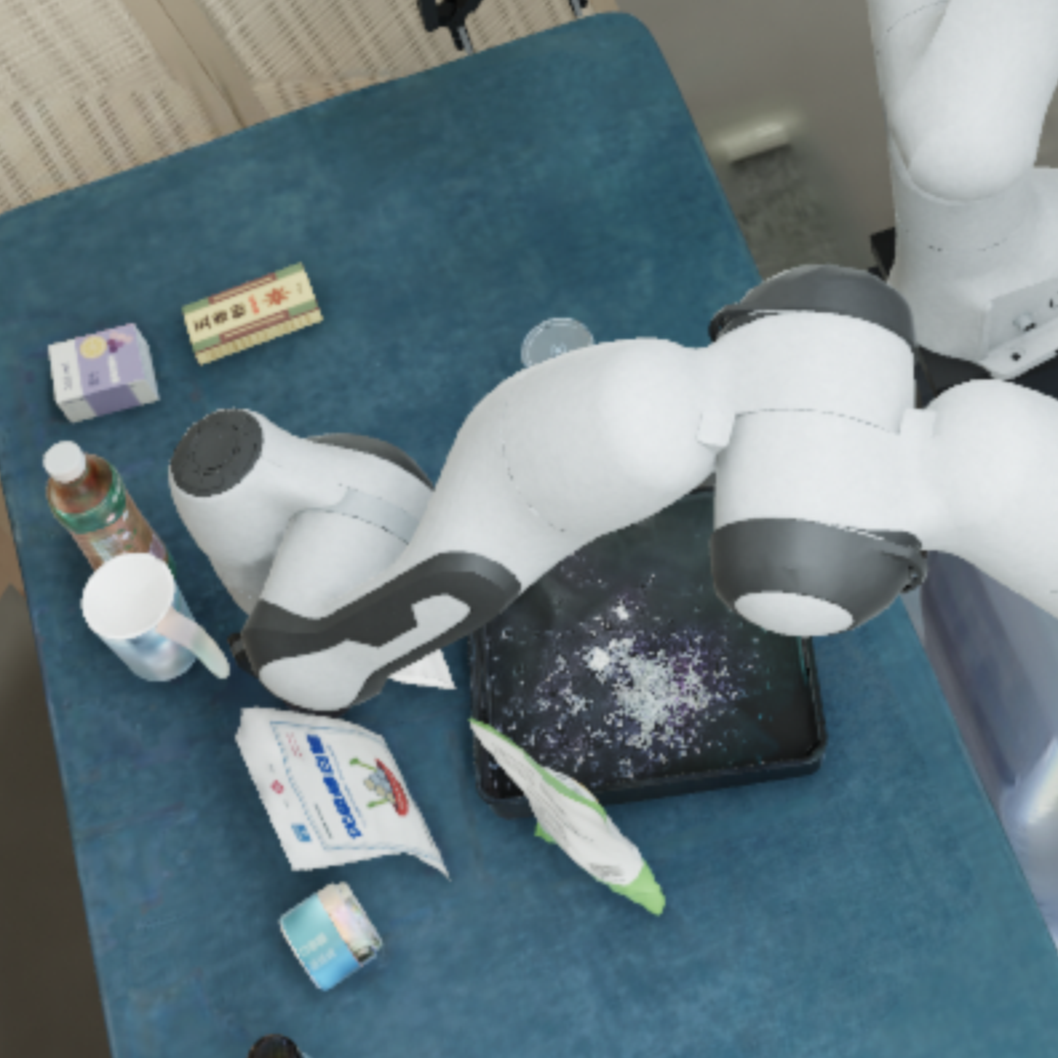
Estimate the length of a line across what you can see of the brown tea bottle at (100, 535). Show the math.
Actual size ≈ 5.6 cm
Edge pixels: (80, 549), (138, 511)
Size in the image = √((138 − 80)² + (549 − 511)²) = 69 px
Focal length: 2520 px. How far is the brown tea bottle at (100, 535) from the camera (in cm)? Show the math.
Depth = focal length × actual size ÷ size in the image = 2520 × 5.6 ÷ 69 = 204.5 cm
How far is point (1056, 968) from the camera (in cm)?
184.2
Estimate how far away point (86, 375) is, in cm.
224.7
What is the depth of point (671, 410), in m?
1.424
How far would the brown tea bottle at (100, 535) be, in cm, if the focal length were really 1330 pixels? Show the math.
Depth = focal length × actual size ÷ size in the image = 1330 × 5.6 ÷ 69 = 107.9 cm
